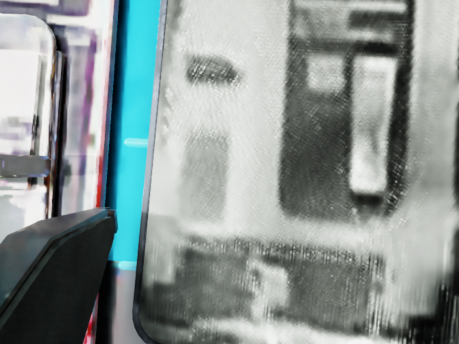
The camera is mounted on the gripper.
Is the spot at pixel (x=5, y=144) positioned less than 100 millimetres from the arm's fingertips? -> Yes.
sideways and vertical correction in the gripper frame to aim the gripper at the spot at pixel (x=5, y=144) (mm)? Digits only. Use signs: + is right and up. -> -70, 16
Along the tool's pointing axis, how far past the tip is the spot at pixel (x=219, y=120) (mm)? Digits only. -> 14
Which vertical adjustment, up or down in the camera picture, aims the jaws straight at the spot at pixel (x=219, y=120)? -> up
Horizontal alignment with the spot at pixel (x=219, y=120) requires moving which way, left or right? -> left
